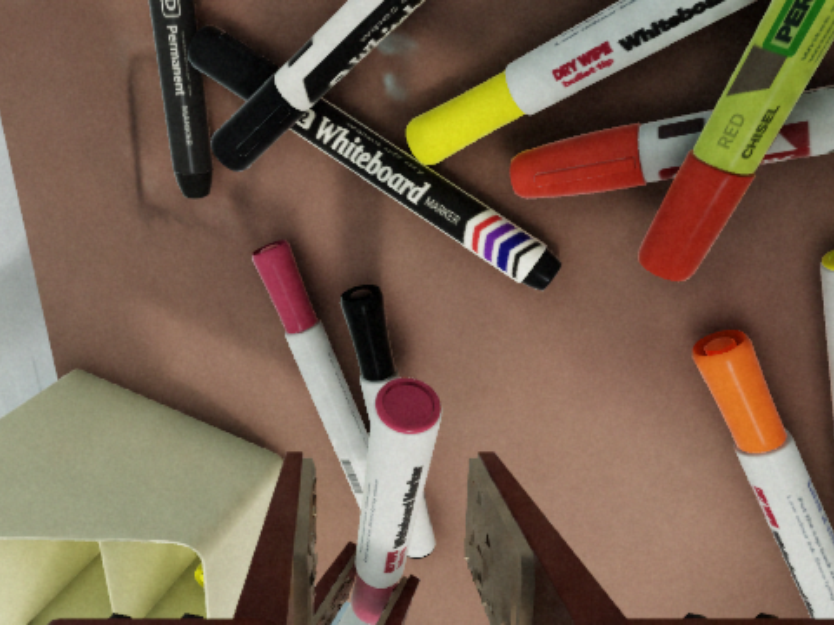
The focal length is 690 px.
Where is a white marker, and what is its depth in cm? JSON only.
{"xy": [410, 434], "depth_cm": 15.6}
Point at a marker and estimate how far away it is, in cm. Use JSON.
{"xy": [814, 542], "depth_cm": 21.5}
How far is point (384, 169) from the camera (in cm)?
22.8
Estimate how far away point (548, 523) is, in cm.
11.1
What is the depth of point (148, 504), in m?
0.31
